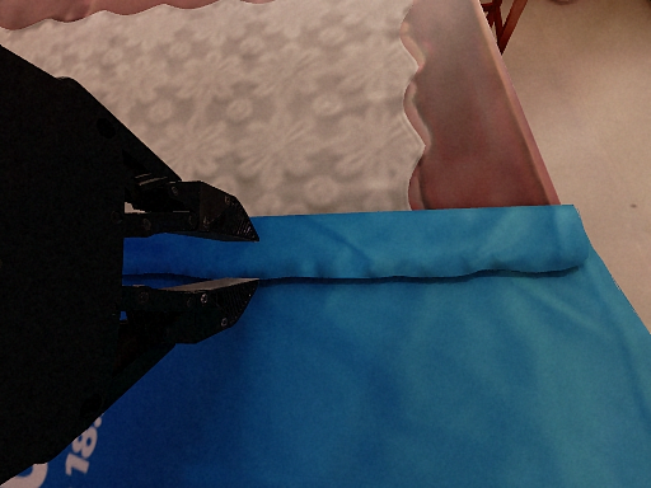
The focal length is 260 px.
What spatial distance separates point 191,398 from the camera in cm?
19.1

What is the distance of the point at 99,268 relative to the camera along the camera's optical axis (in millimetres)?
64

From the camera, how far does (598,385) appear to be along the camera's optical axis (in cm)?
15.9

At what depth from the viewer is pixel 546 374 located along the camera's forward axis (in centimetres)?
16.5

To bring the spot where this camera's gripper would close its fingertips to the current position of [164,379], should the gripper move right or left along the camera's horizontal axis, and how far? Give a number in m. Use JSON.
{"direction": "left", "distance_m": 0.061}

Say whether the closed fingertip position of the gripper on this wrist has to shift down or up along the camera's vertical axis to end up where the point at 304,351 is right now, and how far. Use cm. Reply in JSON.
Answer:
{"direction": "down", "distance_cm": 6.7}

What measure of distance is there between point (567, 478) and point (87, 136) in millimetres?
268

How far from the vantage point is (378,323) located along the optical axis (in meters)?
0.187

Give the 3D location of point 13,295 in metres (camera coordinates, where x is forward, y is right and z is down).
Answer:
(0.048, -0.058, 0.010)

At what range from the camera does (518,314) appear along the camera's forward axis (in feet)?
0.581

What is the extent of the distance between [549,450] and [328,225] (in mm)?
199

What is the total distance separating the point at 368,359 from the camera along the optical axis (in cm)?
18.1

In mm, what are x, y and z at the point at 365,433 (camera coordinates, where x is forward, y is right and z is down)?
(168, 26, 124)

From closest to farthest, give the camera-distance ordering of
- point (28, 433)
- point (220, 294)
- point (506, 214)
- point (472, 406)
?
point (28, 433)
point (220, 294)
point (472, 406)
point (506, 214)

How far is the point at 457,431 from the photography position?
0.162 metres

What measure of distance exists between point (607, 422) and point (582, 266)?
0.095 meters

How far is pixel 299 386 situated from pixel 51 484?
193mm

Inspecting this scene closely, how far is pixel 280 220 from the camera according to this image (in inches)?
8.74

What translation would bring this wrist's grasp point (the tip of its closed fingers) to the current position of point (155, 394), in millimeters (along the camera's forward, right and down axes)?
(1, -66, 102)

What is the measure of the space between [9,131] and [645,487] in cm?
29.8

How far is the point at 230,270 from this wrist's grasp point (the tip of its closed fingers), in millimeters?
25

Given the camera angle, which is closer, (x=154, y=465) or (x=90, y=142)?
(x=90, y=142)

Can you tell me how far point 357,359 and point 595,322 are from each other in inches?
6.21

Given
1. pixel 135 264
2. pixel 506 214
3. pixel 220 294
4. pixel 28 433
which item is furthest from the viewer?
pixel 135 264

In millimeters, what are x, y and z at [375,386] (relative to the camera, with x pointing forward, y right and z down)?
(175, 34, 97)

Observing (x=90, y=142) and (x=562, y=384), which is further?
(x=562, y=384)
